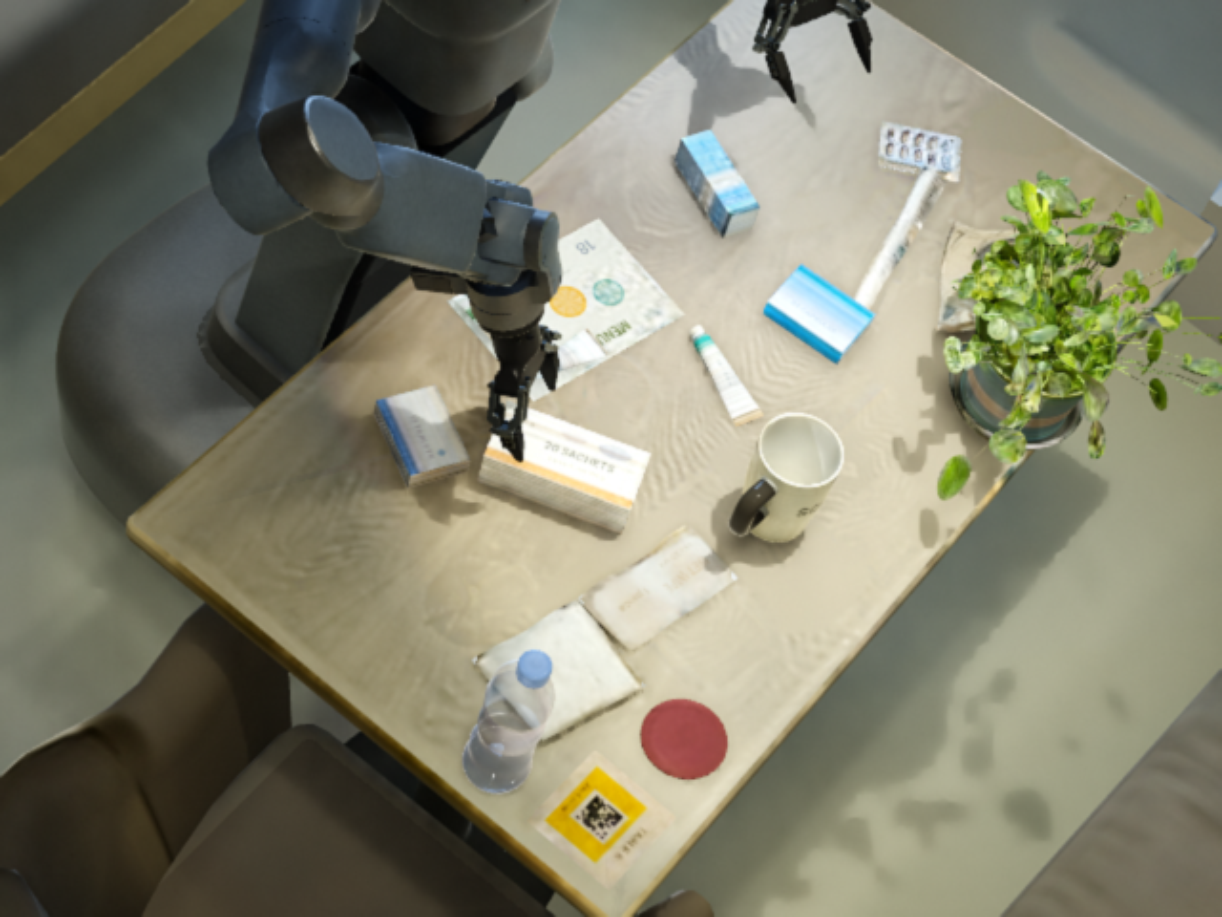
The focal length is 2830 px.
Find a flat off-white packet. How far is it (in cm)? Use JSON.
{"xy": [634, 593], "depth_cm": 291.8}
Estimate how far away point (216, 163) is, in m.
2.360
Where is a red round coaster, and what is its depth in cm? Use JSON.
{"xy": [684, 723], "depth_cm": 285.3}
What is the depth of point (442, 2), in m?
2.743
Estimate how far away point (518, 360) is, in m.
2.809
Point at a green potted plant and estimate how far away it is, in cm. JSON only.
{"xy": [1007, 381], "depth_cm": 301.0}
